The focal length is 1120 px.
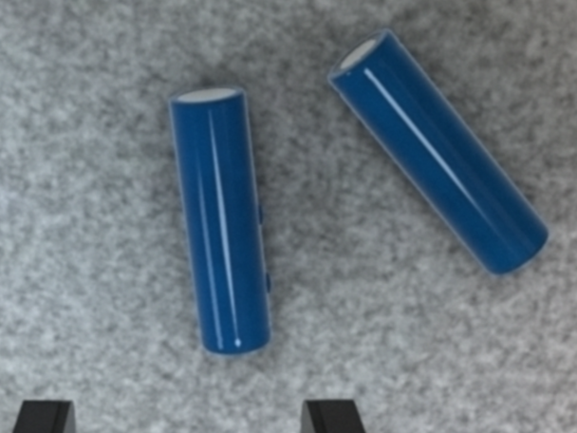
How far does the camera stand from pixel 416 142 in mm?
261

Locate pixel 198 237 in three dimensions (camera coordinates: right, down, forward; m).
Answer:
(-0.021, 0.005, 0.267)

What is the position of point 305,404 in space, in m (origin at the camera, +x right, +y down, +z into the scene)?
(0.002, 0.026, 0.153)

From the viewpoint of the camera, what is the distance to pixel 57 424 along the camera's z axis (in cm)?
14.3

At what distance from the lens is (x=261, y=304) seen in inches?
10.82

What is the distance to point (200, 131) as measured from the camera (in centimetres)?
25.7

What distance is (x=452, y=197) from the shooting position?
0.267 meters

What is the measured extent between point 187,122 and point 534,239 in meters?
0.087

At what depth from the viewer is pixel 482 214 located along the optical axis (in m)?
0.268

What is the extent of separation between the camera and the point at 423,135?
261 mm

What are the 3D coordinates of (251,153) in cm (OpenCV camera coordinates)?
(-0.9, -1.5, 26.8)

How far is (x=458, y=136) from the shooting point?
0.264 metres

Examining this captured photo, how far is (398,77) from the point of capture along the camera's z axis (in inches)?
10.11

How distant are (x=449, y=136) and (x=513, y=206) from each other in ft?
0.078
